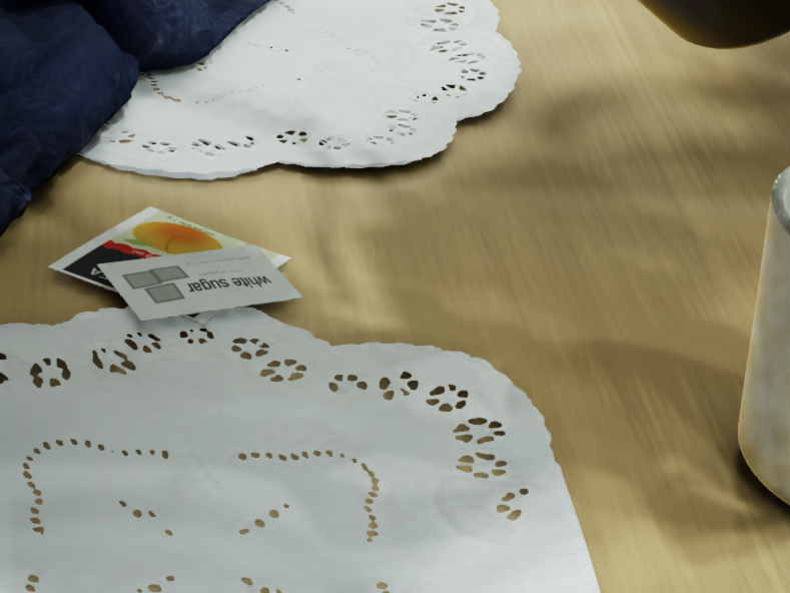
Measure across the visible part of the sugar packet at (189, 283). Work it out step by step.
Physical span ≈ 5.6 cm
Edge pixels: (118, 293), (281, 272)
Span in the image = √((281 − 118)² + (293 − 272)²) = 164 px
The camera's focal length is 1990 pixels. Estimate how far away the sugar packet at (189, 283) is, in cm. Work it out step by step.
Depth = focal length × physical span ÷ span in the image = 1990 × 5.6 ÷ 164 = 68.0 cm
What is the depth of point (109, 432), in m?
0.569
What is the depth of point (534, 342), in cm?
65.8
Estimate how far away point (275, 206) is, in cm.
70.7
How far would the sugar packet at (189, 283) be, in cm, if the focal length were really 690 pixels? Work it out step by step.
Depth = focal length × physical span ÷ span in the image = 690 × 5.6 ÷ 164 = 23.6 cm
